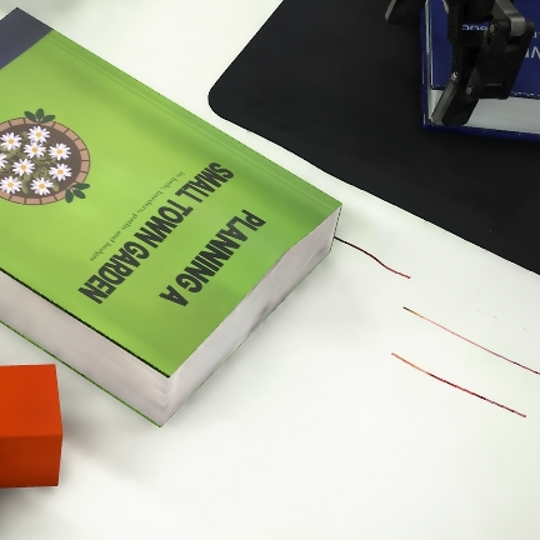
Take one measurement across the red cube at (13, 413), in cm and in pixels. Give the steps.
True size ≈ 6.9 cm
Edges: (12, 365), (16, 487)
Apparent size = √((16 - 12)² + (487 - 365)²) = 122 px
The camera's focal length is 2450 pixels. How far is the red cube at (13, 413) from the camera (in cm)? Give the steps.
Depth = focal length · true size / apparent size = 2450 · 6.9 / 122 = 138.6 cm
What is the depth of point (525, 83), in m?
1.557
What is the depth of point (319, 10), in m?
1.644
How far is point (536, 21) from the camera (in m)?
1.595
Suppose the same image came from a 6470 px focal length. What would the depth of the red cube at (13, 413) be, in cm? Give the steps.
Depth = focal length · true size / apparent size = 6470 · 6.9 / 122 = 365.9 cm
